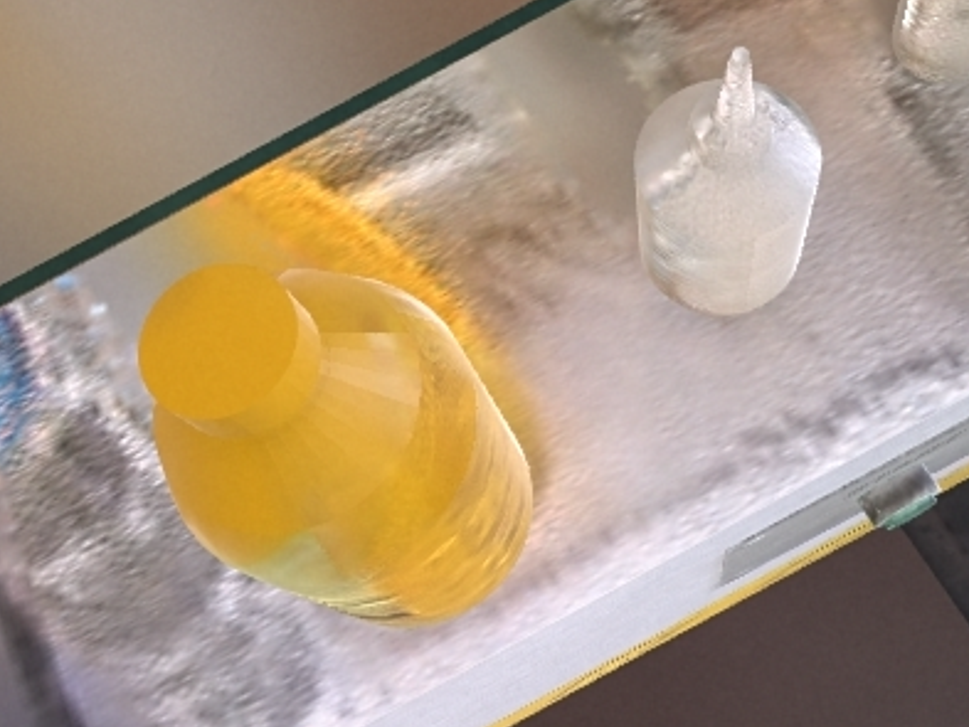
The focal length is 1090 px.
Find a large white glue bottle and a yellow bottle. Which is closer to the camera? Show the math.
Large white glue bottle: at (718, 235), depth ≈ 30.6 cm
Yellow bottle: at (380, 513), depth ≈ 24.2 cm
Compare the depths: 24.2 < 30.6
Closer to the camera: yellow bottle
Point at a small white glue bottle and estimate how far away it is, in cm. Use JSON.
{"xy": [962, 38], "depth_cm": 35.3}
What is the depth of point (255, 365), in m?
0.21
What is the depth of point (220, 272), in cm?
22.3
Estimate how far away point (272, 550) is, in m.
0.24
